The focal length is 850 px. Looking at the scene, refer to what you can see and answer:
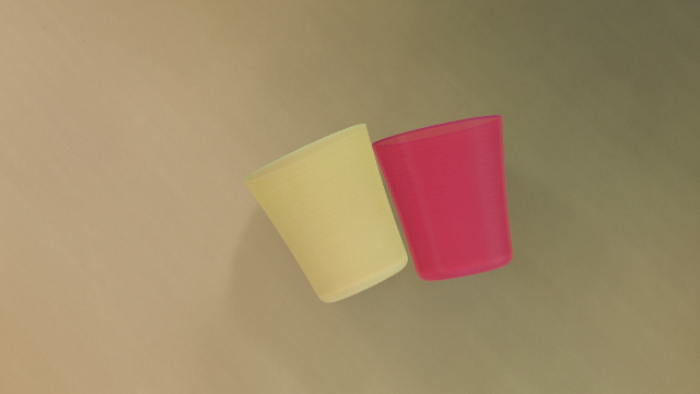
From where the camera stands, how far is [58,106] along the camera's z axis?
20.06 inches

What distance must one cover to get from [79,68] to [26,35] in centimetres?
3.9

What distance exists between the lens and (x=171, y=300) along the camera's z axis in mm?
491

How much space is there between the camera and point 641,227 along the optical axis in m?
0.506

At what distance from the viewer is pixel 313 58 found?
0.519 metres

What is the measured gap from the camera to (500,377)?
489 mm

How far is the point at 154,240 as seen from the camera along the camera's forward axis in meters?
0.497

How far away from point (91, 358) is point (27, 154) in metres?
0.126

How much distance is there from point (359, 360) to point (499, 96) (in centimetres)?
18.0

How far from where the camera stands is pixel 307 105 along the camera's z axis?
1.685 ft

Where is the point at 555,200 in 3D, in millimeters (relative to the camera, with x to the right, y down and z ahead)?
(123, 2, 508)

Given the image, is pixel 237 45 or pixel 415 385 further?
pixel 237 45

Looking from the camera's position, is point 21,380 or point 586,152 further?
point 586,152

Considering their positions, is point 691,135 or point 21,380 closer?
point 21,380

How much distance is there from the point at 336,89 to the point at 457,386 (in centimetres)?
19.0

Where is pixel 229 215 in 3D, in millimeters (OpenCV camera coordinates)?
(-71, 11, 501)

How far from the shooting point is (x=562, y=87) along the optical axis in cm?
52.0

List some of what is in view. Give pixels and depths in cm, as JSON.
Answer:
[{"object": "yellow plastic cup", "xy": [317, 185], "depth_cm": 43.7}, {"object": "pinkish red plastic cup", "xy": [418, 172], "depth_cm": 44.5}]
